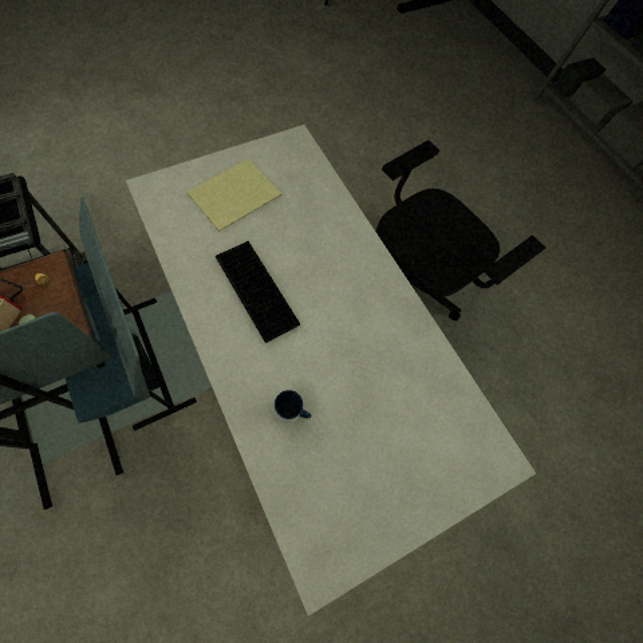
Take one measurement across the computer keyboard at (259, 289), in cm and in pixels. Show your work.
Actual span ≈ 12.3 cm
Opposite edges: (241, 300), (273, 281)
Apparent span = √((273 - 241)² + (300 - 281)²) = 37 px
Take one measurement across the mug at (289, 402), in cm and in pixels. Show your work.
Actual span ≈ 9.2 cm
Opposite edges: (287, 390), (294, 421)
Apparent span = √((294 - 287)² + (421 - 390)²) = 32 px
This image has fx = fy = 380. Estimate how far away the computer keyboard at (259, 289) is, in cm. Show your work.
Depth = focal length × actual span / apparent span = 380 × 12.3 / 37 = 126.3 cm
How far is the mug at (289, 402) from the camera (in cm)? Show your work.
Depth = focal length × actual span / apparent span = 380 × 9.2 / 32 = 109.2 cm
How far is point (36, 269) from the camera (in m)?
1.32
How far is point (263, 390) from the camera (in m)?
1.15
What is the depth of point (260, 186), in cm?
143.4
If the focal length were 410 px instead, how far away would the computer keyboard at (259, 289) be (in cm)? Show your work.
Depth = focal length × actual span / apparent span = 410 × 12.3 / 37 = 136.3 cm
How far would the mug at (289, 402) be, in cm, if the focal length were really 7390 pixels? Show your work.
Depth = focal length × actual span / apparent span = 7390 × 9.2 / 32 = 2124.6 cm
